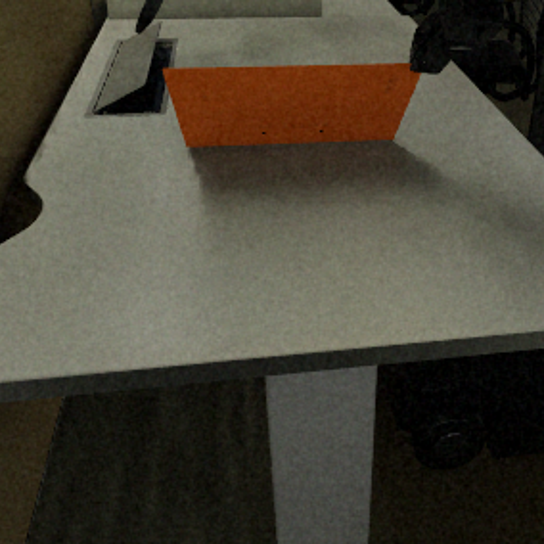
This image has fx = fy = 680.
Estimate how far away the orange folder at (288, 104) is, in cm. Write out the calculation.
Real span ~ 34.0 cm
Opposite edges: (174, 107), (409, 102)
Apparent span = sqrt((409 - 174)**2 + (107 - 102)**2) = 235 px
Distance = focal length * real span / apparent span = 680 * 34.0 / 235 = 98.4 cm
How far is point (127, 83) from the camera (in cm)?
126.0
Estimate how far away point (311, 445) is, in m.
0.969
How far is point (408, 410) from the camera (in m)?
1.626
